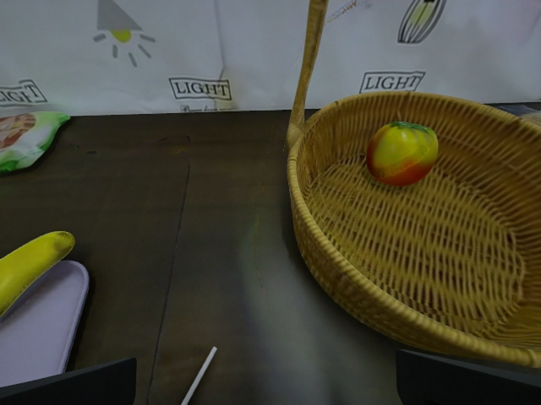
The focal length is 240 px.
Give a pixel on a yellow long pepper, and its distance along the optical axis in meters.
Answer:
[32,261], 0.199 meters

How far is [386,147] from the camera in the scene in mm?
243

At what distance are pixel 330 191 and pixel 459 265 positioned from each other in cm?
13.8

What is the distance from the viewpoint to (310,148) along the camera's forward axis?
0.825ft

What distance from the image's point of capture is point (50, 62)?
34.1 cm

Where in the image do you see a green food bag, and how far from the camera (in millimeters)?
[36, 132], 340 millimeters

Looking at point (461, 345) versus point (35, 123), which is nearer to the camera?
point (461, 345)

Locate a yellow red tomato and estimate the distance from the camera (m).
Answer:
[396, 148], 0.238 m

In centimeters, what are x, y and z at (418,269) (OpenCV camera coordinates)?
(13.4, 6.1, 21.6)

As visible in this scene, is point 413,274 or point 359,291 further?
point 413,274

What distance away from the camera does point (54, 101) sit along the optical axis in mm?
388

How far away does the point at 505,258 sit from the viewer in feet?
0.72

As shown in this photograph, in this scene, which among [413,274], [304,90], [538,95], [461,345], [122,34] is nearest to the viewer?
[461,345]

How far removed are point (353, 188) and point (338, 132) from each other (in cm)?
6.8

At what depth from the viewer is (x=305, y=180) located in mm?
270

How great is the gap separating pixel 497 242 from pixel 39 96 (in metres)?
0.64

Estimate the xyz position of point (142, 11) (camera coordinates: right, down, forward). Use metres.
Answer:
(-0.155, -0.231, 0.288)

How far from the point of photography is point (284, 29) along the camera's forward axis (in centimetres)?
29.5

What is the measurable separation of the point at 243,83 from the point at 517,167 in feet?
1.11

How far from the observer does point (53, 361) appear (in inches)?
7.28
